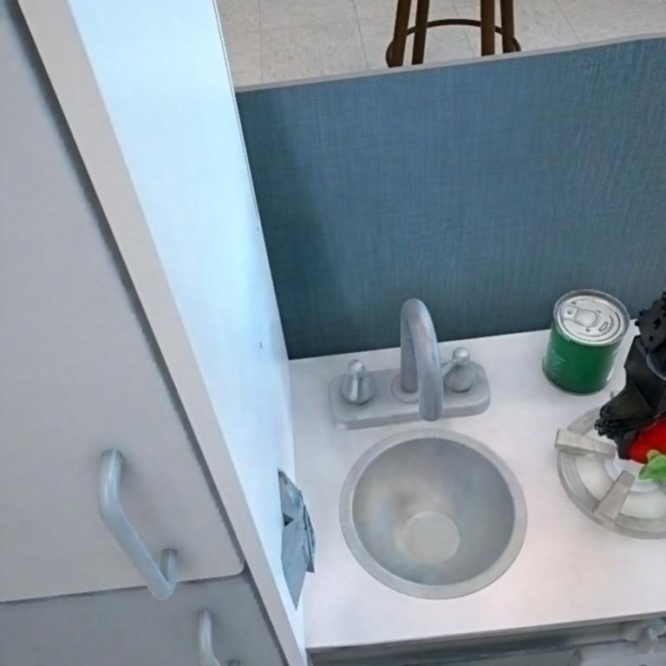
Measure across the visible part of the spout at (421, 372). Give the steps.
Actual span ~ 9.4 cm
Edges: (421, 301), (421, 417)
Span in pixels = 417 - 301 = 116 px
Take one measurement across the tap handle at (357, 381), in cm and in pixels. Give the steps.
Actual span ~ 2.6 cm
Edges: (344, 381), (372, 381)
Span in pixels = 372 - 344 = 28 px
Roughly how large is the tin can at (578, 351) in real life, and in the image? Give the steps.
Actual span ~ 10.4 cm
Edges: (564, 392), (600, 291)
Span in pixels = sqrt((600 - 564)**2 + (392 - 291)**2) = 107 px
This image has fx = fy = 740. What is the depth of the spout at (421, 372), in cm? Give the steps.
Distance = focal length * actual span / span in pixels = 740 * 9.4 / 116 = 60.0 cm
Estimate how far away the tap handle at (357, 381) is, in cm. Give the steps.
Distance = focal length * actual span / span in pixels = 740 * 2.6 / 28 = 68.7 cm
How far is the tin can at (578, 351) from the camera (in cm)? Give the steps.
Distance = focal length * actual span / span in pixels = 740 * 10.4 / 107 = 71.9 cm
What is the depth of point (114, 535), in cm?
32.2
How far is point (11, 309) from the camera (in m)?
0.254
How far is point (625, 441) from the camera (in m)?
0.590
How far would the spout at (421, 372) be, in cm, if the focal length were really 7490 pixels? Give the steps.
Distance = focal length * actual span / span in pixels = 7490 * 9.4 / 116 = 606.9 cm
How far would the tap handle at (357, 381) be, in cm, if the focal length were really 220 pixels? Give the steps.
Distance = focal length * actual span / span in pixels = 220 * 2.6 / 28 = 20.4 cm
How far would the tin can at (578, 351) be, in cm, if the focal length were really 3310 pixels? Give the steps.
Distance = focal length * actual span / span in pixels = 3310 * 10.4 / 107 = 321.7 cm
